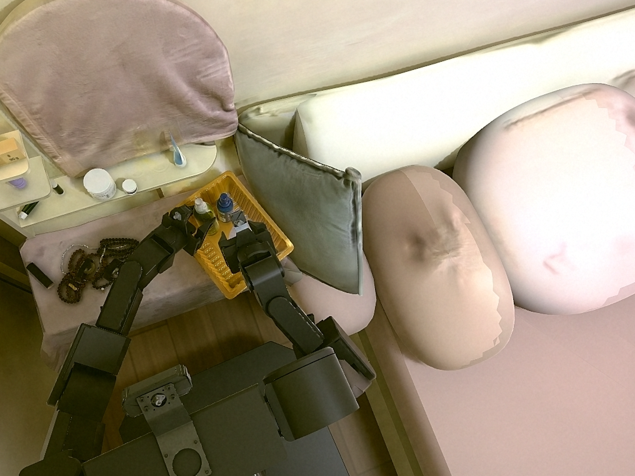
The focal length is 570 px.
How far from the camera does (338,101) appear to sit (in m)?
1.48

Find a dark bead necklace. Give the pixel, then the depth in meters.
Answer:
(120,243), 1.432 meters

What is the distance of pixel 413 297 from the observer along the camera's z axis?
1499 millimetres

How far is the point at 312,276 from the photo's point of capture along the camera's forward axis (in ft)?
5.03

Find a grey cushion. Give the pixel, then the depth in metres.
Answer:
(324,198), 1.303 metres

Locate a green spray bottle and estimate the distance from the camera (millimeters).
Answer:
(204, 218), 1327 millimeters

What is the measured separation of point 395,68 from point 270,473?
128.8 cm

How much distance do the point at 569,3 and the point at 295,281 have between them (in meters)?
1.09

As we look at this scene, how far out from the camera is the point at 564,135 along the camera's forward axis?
1560 millimetres

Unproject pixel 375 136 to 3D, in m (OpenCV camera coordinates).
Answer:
(0.156, -0.272, 1.518)

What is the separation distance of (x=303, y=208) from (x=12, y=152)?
0.62 meters

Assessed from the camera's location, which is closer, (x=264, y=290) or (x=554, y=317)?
(x=264, y=290)

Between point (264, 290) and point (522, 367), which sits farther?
point (522, 367)

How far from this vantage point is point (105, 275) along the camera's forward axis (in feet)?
4.53

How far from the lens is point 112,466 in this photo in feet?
2.53

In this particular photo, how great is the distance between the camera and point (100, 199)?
53.37 inches

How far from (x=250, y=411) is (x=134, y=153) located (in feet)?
2.64

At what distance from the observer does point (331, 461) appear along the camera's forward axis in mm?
1815

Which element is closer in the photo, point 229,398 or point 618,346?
point 229,398

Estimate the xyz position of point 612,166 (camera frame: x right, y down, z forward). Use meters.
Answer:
(0.814, -0.197, 1.565)
